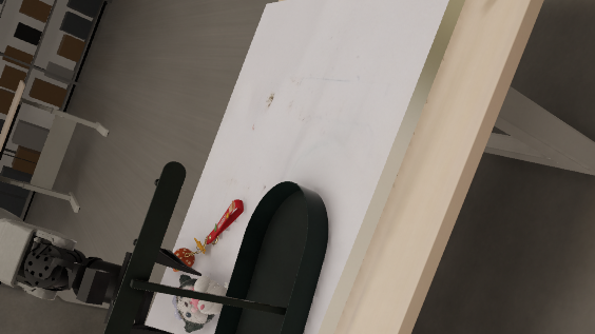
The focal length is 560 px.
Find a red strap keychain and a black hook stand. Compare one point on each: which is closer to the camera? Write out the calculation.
Red strap keychain: pixel (227, 218), depth: about 84.1 cm
Black hook stand: pixel (266, 299), depth: about 70.5 cm
Depths: 70.5 < 84.1
Answer: black hook stand
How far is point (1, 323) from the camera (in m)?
1.053
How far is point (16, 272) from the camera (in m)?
0.833
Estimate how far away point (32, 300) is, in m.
1.096
